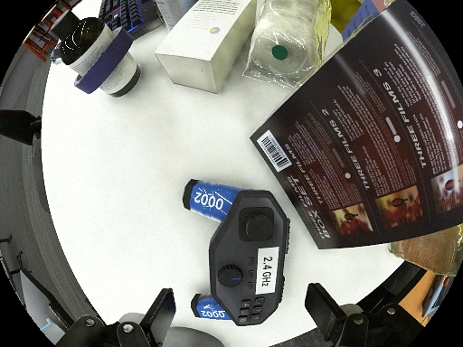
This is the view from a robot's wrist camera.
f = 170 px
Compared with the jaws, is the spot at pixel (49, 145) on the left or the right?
left

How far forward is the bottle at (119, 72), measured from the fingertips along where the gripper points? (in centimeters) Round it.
about 3 centimeters

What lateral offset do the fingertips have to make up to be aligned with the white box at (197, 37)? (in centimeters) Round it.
left 4 centimeters

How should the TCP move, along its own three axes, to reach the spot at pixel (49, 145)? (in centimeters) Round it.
left 35 centimeters / up 14 centimeters / forward 8 centimeters

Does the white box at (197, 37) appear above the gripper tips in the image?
yes

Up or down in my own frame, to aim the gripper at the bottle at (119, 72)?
up

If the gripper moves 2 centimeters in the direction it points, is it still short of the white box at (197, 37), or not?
no

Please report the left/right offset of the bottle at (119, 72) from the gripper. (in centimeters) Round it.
left 13 centimeters

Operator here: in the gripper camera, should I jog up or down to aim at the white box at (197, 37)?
up

